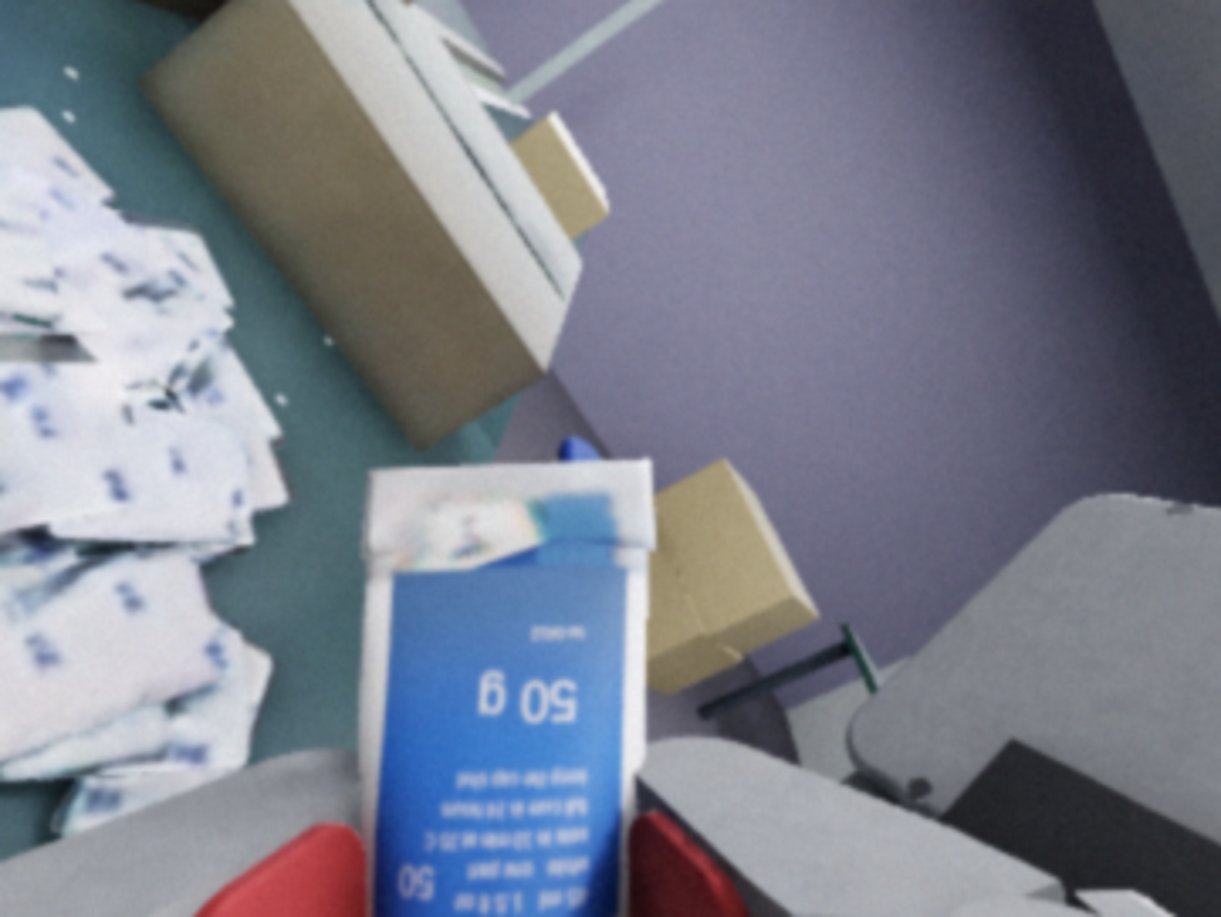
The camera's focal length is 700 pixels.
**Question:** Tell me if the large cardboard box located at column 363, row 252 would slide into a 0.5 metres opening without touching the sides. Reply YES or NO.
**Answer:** YES

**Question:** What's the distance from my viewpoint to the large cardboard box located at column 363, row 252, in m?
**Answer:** 0.386

